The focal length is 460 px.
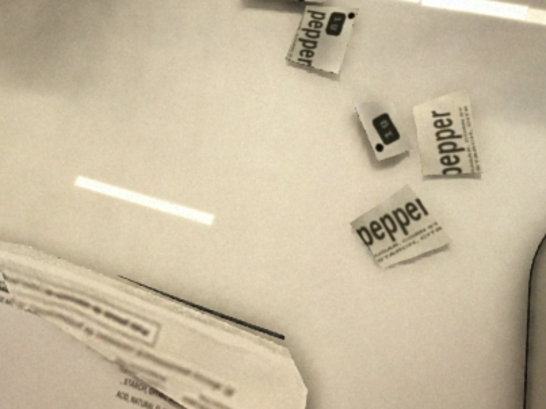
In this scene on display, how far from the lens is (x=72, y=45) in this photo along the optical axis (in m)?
0.20

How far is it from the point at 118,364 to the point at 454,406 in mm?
111

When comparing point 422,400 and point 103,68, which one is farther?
point 103,68

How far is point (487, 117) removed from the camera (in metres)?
0.17

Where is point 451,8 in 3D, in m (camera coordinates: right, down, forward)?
(0.072, -0.080, 0.182)

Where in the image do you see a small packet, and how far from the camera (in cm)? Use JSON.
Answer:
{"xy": [313, 49], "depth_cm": 18.4}

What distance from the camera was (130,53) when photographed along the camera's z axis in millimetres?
196

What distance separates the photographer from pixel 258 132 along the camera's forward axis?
182 millimetres

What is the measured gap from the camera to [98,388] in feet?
0.55

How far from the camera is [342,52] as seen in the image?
182 mm

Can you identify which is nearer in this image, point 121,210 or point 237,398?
point 237,398

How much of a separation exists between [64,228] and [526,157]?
0.577ft

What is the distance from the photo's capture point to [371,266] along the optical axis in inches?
6.59

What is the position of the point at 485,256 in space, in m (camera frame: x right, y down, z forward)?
(0.072, 0.017, 0.163)

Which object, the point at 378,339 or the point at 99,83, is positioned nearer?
the point at 378,339

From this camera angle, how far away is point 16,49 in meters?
0.20

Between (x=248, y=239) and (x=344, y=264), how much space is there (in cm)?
3.6
